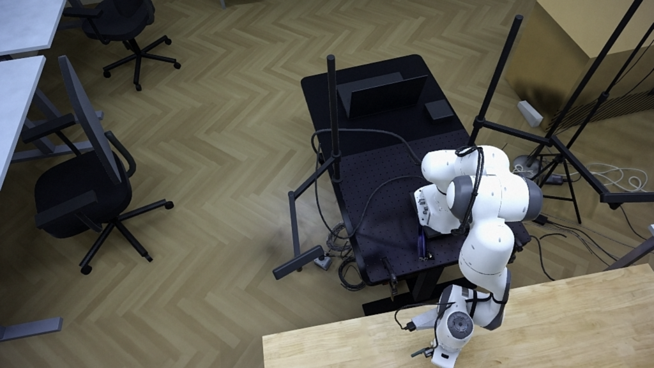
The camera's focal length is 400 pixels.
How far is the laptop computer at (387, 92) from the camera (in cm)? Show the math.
Physical size ≈ 41.0 cm
Edge pixels: (342, 103), (424, 85)
Apparent size = √((424 - 342)² + (103 - 85)²) = 84 px
Distance = focal length × physical size / apparent size = 400 × 41.0 / 84 = 195.2 cm
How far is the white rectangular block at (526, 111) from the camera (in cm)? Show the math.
Physical size ≈ 22.0 cm
Edge pixels: (518, 103), (539, 124)
Apparent size = √((539 - 518)² + (124 - 103)²) = 30 px
Distance = focal length × physical size / apparent size = 400 × 22.0 / 30 = 293.3 cm
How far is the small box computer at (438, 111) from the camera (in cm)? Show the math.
Physical size ≈ 11.7 cm
Edge pixels: (426, 115), (450, 109)
Apparent size = √((450 - 426)² + (115 - 109)²) = 25 px
Distance = focal length × physical size / apparent size = 400 × 11.7 / 25 = 187.2 cm
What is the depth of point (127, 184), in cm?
211.8
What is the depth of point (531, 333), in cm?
140.7
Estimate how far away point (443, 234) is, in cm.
156.3
